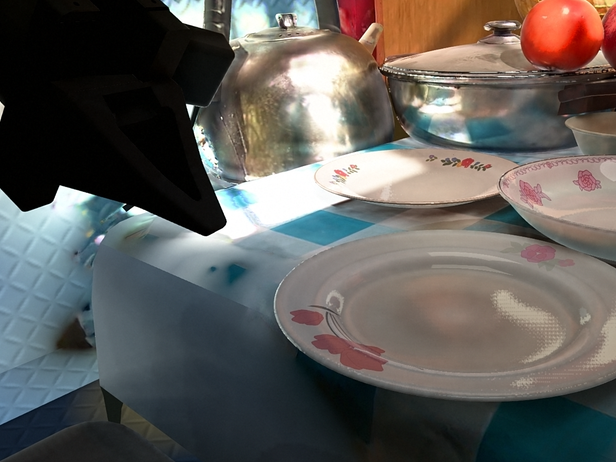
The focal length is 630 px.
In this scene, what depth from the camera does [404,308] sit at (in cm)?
32.2

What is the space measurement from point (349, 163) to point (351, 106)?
0.126 metres

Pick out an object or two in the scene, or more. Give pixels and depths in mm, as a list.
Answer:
- red tomato (559, 48): 545 mm
- small white plate (385, 168): 582 mm
- large white plate (389, 333): 299 mm

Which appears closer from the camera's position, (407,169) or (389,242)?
(389,242)

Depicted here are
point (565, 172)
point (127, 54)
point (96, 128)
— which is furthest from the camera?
point (565, 172)

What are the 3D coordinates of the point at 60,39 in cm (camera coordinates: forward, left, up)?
(26.4, 10.3, 8.0)

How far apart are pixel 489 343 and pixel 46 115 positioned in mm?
217

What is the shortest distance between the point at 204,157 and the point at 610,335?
0.533 metres

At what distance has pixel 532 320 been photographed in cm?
30.3

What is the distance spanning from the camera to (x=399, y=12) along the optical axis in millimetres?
934

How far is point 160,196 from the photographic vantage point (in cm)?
27.1

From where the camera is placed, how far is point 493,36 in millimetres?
676

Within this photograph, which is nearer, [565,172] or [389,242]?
[389,242]

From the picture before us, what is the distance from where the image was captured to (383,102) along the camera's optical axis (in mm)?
723

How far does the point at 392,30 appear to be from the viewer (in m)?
0.953

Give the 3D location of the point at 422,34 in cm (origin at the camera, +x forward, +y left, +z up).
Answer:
(91.7, -16.6, 28.4)

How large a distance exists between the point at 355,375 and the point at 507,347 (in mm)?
80

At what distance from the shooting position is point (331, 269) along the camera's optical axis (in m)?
0.350
